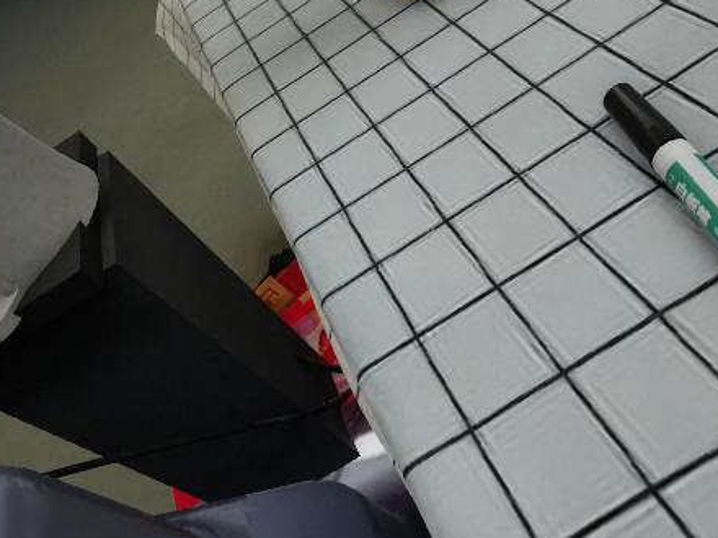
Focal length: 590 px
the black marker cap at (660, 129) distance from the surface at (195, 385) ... 37.1 cm.
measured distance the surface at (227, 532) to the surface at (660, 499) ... 30.8 cm.
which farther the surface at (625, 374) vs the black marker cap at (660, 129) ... The black marker cap at (660, 129).
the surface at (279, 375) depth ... 52.4 cm.
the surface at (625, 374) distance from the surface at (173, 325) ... 31.5 cm.
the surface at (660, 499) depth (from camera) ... 16.1 cm.
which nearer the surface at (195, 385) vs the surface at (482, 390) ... The surface at (482, 390).
